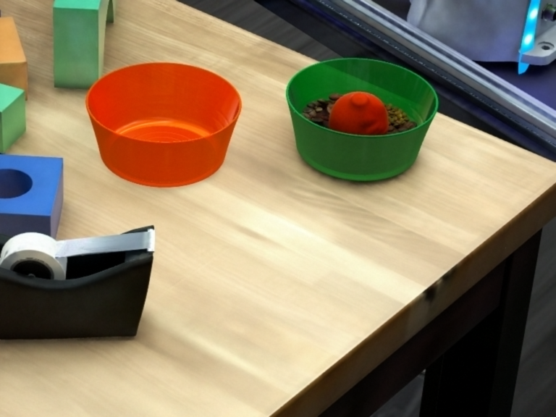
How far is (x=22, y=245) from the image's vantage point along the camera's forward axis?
3.904 feet

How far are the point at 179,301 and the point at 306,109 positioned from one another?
0.244m

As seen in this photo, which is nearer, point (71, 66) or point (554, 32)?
point (71, 66)

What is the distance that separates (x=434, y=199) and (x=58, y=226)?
28.9 cm

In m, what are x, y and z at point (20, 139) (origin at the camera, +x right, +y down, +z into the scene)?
(-0.203, -0.054, 1.417)

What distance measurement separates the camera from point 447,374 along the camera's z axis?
1525 millimetres

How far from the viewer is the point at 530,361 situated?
279.8cm

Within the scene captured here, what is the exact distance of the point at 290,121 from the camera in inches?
57.55

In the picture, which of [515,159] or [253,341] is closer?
[253,341]

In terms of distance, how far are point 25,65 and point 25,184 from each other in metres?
0.163

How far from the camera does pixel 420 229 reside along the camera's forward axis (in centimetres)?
134.6

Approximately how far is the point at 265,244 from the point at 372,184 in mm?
119

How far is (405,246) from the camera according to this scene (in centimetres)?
132.6

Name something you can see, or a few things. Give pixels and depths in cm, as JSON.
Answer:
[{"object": "black tape dispenser", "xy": [117, 283], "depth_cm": 119.1}, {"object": "orange bowl", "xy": [177, 124], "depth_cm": 144.0}, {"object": "green bowl", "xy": [323, 151], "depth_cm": 137.9}]

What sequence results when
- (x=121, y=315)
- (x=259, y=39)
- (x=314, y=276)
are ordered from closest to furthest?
(x=121, y=315) < (x=314, y=276) < (x=259, y=39)

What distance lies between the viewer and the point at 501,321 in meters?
1.461

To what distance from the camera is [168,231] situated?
1.325 meters

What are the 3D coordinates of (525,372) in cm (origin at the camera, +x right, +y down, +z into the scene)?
(38.2, 25.3, 277.6)
